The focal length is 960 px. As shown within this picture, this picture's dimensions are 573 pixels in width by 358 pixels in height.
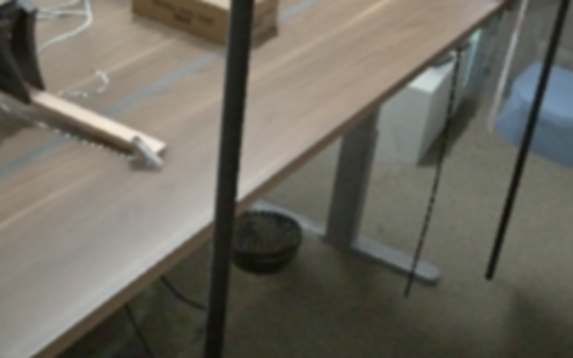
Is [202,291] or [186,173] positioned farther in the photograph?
[202,291]

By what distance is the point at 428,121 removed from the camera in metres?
2.958

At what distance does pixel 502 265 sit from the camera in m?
2.623

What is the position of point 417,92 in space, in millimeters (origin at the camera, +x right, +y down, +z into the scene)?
(395, -260, 2883)

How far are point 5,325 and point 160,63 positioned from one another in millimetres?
622

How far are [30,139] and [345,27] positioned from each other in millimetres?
655

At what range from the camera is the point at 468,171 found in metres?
3.023

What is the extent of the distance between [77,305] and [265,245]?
140.9 cm

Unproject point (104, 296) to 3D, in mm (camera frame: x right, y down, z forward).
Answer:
(-195, 126, 1041)

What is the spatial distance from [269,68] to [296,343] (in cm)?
91.9

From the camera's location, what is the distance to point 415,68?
5.289ft

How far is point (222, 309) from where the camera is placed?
3.383 feet

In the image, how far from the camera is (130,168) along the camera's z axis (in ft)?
4.112

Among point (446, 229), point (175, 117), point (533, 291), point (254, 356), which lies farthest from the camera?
point (446, 229)

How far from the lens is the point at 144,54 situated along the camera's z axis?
1528 mm

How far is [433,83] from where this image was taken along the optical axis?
2.909 metres

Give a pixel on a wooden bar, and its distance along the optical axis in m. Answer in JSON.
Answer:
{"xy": [135, 139], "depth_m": 1.260}

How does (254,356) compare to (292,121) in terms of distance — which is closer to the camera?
(292,121)
